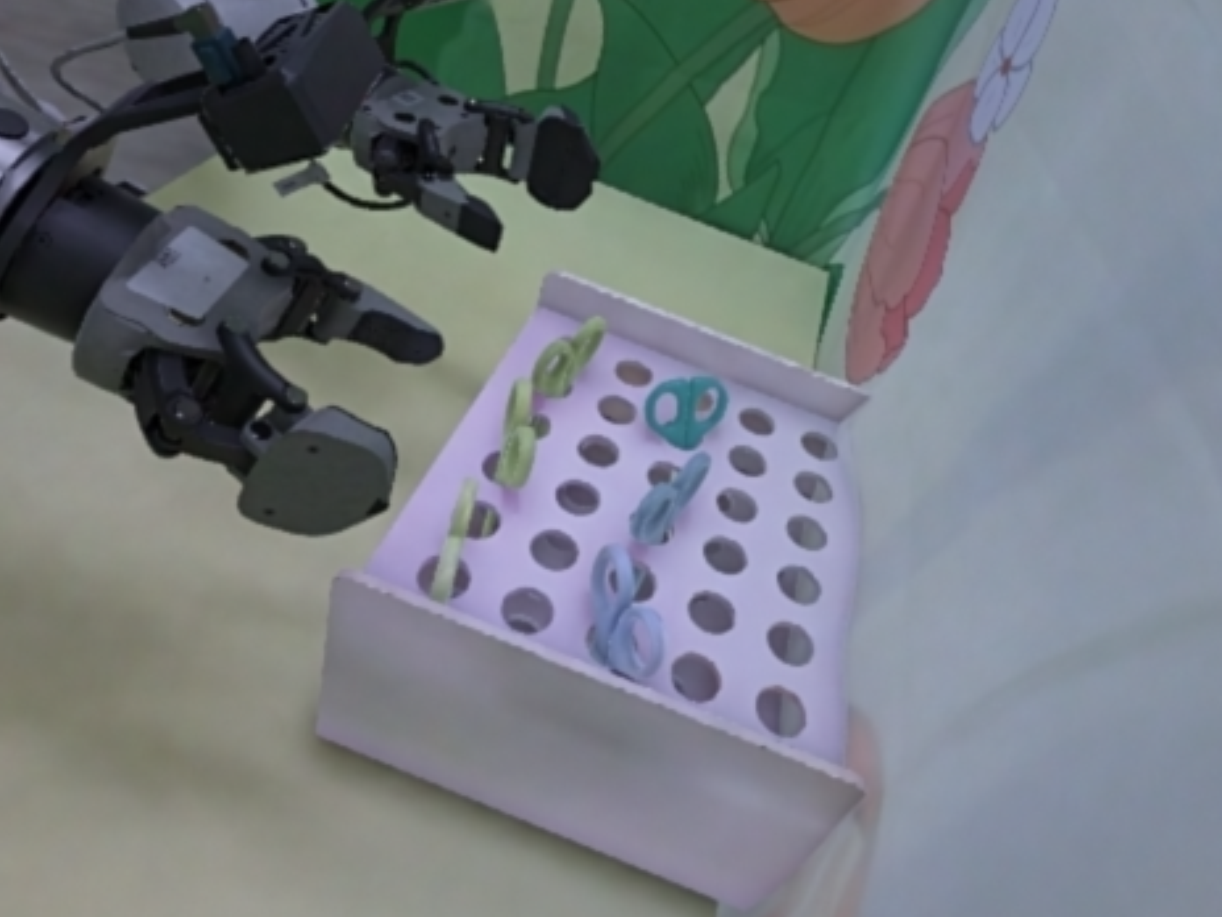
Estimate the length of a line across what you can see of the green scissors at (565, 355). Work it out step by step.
Real span ≈ 5.8 cm
Opposite edges: (538, 392), (595, 316)
Apparent span = √((595 − 538)² + (392 − 316)²) = 95 px
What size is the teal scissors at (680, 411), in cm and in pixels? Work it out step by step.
Real span ≈ 4.7 cm
Opposite edges: (660, 434), (712, 376)
Apparent span = √((712 − 660)² + (434 − 376)²) = 78 px
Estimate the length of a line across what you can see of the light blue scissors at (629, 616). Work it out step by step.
Real span ≈ 5.1 cm
Opposite edges: (629, 561), (629, 677)
Apparent span = 677 − 561 = 116 px
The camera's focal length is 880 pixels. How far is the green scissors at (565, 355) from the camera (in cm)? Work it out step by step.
Depth = focal length × real span / apparent span = 880 × 5.8 / 95 = 53.7 cm
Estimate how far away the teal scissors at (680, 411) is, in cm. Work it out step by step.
Depth = focal length × real span / apparent span = 880 × 4.7 / 78 = 53.0 cm
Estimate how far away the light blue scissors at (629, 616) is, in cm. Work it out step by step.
Depth = focal length × real span / apparent span = 880 × 5.1 / 116 = 38.7 cm
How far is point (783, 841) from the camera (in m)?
0.413
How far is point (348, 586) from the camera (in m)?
0.382
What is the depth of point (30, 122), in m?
0.292
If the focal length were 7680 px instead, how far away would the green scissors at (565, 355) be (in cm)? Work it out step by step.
Depth = focal length × real span / apparent span = 7680 × 5.8 / 95 = 468.9 cm
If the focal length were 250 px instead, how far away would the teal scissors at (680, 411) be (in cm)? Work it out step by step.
Depth = focal length × real span / apparent span = 250 × 4.7 / 78 = 15.1 cm
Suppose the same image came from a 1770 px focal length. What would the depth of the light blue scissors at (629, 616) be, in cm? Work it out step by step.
Depth = focal length × real span / apparent span = 1770 × 5.1 / 116 = 77.8 cm
